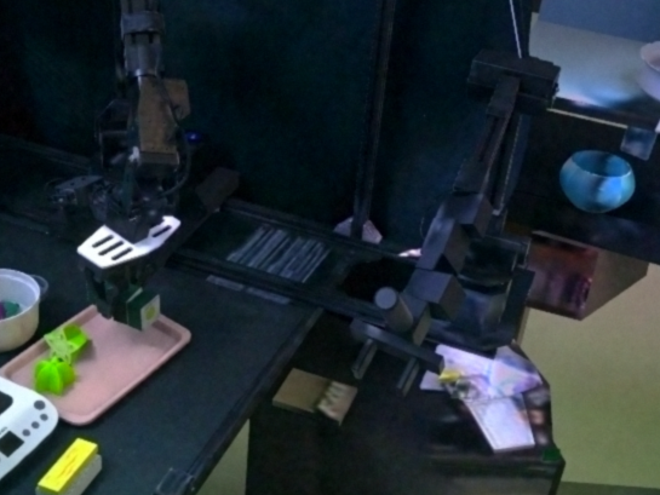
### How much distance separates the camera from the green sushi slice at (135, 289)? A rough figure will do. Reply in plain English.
The z-distance from the camera to the green sushi slice at (135, 289) is 120 cm.

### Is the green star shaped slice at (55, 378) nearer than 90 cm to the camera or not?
No.

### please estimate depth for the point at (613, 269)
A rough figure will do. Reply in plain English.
The depth at the point at (613, 269) is 176 cm.

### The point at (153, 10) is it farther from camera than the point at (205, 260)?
No.

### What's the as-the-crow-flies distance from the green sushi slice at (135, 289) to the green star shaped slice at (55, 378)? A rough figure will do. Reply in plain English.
The green sushi slice at (135, 289) and the green star shaped slice at (55, 378) sit about 15 cm from each other.

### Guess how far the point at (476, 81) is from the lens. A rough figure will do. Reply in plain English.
The camera sees the point at (476, 81) at a depth of 110 cm.

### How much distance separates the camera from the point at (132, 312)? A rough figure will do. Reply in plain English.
Looking through the camera, the point at (132, 312) is about 118 cm away.

